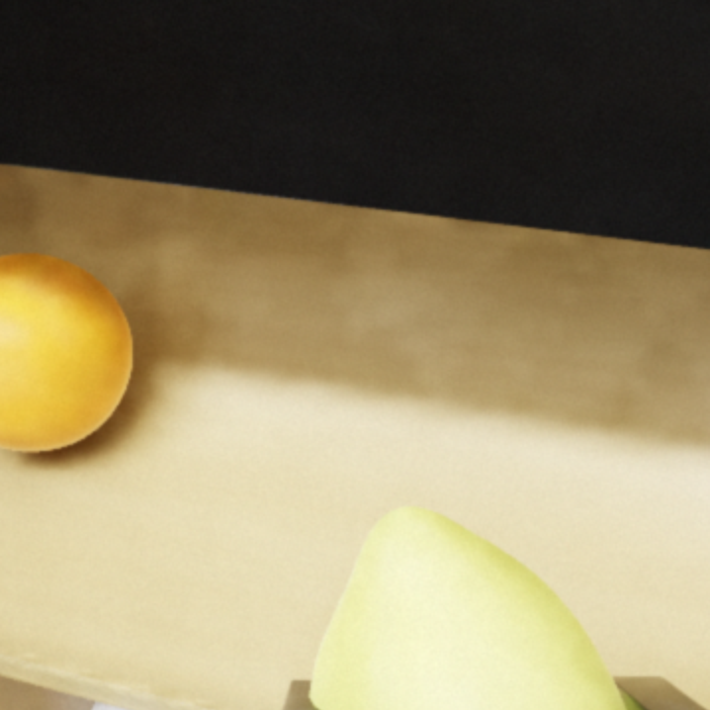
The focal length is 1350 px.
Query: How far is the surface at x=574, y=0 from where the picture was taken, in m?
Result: 0.265 metres
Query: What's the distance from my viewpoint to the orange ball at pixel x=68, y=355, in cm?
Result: 26.2 centimetres
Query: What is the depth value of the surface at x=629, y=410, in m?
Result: 0.272 metres
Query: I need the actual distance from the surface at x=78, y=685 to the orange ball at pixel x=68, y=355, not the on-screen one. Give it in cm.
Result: 6.3 centimetres
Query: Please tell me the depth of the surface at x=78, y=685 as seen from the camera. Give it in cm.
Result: 25.2 centimetres
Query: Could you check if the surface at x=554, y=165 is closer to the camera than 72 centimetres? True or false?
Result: true
